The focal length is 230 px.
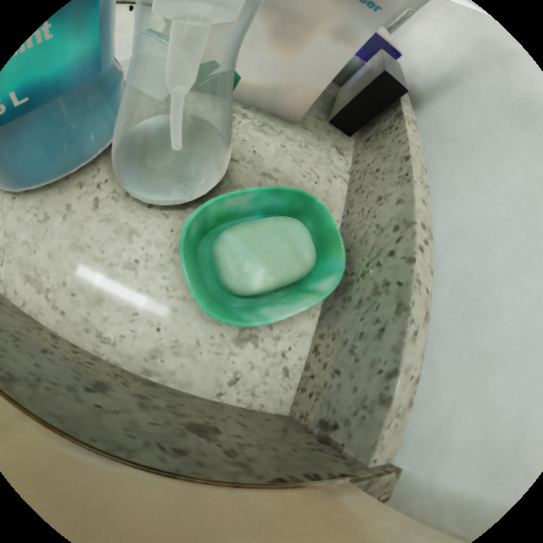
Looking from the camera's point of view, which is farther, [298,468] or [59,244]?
[59,244]

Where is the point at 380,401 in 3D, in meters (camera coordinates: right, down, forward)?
(0.045, 0.054, 0.078)

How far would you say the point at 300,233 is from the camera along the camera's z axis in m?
0.131

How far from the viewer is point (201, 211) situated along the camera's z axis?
4.22 inches

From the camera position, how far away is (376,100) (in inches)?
6.08

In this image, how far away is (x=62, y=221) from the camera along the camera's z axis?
9.4cm

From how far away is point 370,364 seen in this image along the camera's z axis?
94 millimetres

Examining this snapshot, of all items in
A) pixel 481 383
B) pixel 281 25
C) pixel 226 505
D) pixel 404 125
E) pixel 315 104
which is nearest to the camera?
pixel 226 505

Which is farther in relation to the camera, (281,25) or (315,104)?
(315,104)

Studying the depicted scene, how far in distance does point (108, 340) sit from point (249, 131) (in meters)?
0.170

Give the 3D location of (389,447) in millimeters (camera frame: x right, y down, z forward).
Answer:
(49, 74, 69)

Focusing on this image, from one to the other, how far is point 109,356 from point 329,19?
0.237 meters

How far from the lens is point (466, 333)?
0.073m

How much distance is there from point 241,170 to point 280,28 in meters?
0.108

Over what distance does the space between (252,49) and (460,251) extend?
181mm

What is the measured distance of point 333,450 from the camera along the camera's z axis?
0.082 meters

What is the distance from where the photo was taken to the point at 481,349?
0.063 m
